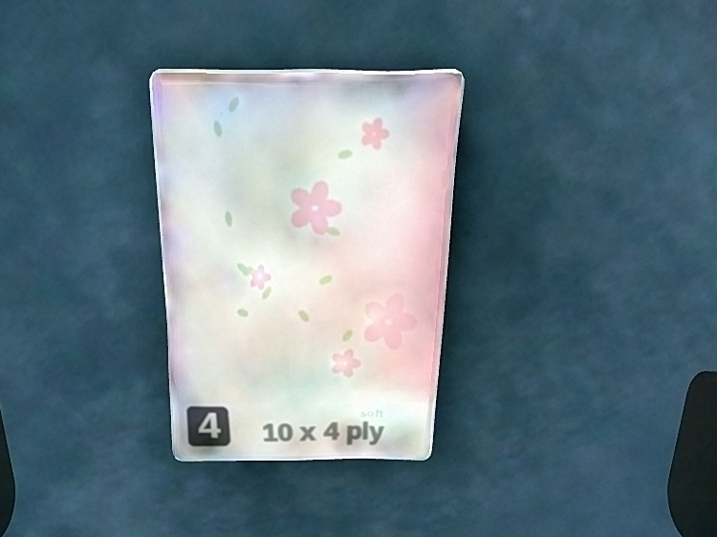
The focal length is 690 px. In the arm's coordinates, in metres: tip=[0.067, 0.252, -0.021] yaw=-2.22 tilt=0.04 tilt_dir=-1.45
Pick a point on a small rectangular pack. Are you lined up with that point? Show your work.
Small rectangular pack: at (331, 194)
Spot straight below the gripper: (332, 328)
Offset right in the image ≈ -0.001 m
Offset up in the image ≈ 0.024 m
Image right, in the arm's axes = (cos(yaw), sin(yaw)) = (cos(-2.22), sin(-2.22)) = (-0.605, -0.797)
Image up, in the arm's axes = (-sin(yaw), cos(yaw)) = (0.797, -0.605)
Move = offset right × image right + offset up × image up = -0.001 × (-0.605, -0.797) + 0.024 × (0.797, -0.605) = (0.020, -0.014) m
Goal = tip + move = (0.067, 0.252) + (0.020, -0.014) = (0.087, 0.238) m
Length of the move = √(0.020² + (-0.014)²) = 0.024 m
Lined up (within 0.02 m)? 0.024 ≥ 0.02, so no
